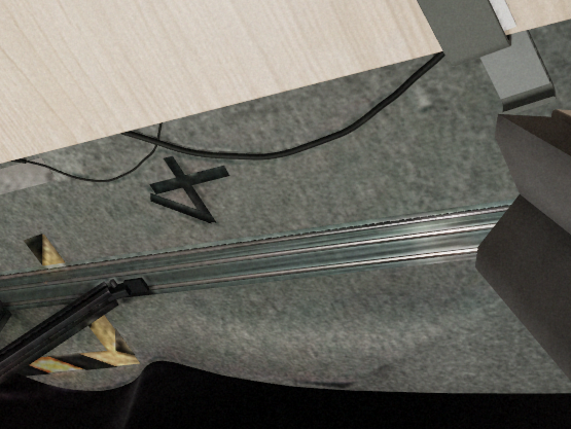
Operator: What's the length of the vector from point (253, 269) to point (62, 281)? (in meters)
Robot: 0.38
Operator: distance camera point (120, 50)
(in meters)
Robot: 0.28
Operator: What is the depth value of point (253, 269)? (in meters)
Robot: 1.26
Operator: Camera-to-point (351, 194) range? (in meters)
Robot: 1.13
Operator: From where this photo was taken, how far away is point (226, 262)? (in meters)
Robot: 1.26
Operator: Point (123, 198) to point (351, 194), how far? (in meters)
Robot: 0.37
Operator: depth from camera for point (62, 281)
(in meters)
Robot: 1.40
